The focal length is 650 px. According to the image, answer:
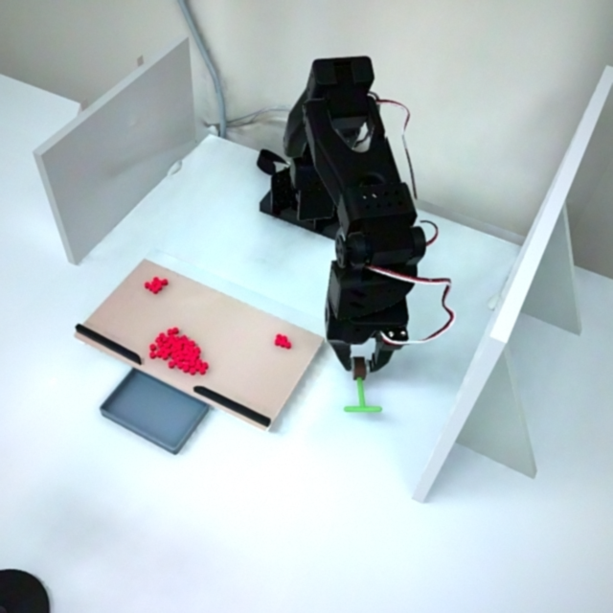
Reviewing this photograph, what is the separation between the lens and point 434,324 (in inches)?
26.46

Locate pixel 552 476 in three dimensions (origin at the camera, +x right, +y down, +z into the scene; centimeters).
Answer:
(21.8, 15.1, 57.3)

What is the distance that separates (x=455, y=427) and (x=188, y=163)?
516 mm

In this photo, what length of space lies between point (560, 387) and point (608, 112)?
10.67 inches

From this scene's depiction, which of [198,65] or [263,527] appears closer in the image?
[263,527]

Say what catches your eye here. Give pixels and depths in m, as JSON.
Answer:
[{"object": "grey tray", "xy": [145, 393], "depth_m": 0.601}, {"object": "long thin tube", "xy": [207, 58], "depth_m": 0.789}, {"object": "beige board", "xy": [253, 371], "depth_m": 0.604}]

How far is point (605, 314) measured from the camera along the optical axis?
2.273 ft

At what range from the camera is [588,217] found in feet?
2.35

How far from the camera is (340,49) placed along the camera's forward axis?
2.325 feet

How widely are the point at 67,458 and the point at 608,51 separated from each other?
0.60m

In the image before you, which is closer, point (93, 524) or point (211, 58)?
point (93, 524)

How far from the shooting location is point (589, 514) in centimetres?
55.3

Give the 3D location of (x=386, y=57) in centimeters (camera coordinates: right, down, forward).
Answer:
(8.6, -26.6, 69.1)

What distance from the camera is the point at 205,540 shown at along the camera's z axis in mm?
522

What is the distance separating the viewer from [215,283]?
69.1 cm

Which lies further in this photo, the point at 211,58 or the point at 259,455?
the point at 211,58

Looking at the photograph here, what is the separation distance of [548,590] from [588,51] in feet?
1.55

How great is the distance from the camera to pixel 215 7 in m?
0.74
